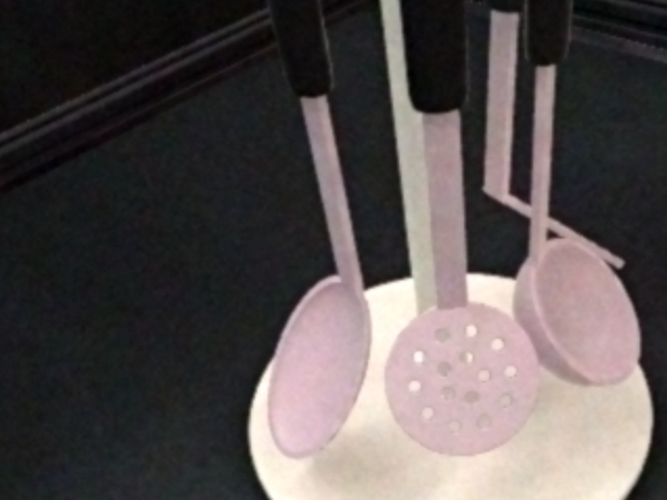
Input: How much more distant than the toy ladle located at (573, 331) is the spot at pixel (642, 241)?
[A] 1.0 cm [B] 4.5 cm [C] 9.7 cm [D] 2.1 cm
Output: C
Input: How much more distant than the toy serving spoon located at (343, 321) is the spot at pixel (247, 203)?
[A] 4.3 cm [B] 16.6 cm [C] 10.6 cm [D] 6.7 cm
Output: B
Input: How much more distant than the spot at pixel (312, 471) is the spot at pixel (168, 170)?
[A] 9.7 cm [B] 17.2 cm
Output: B
Input: In this picture, how far from the camera is the spot at pixel (203, 155)?
[A] 45.9 cm [B] 17.2 cm [C] 28.1 cm
Output: A
Input: For this image, is the camera closer to the spot at pixel (381, 134) or not, when compared with the spot at pixel (530, 440)?
[A] Yes [B] No
Output: B
Input: Kindly provide the distance between the toy serving spoon located at (343, 321) and the toy ladle located at (573, 331).
[A] 6.8 cm [B] 3.5 cm [C] 13.0 cm
Output: A
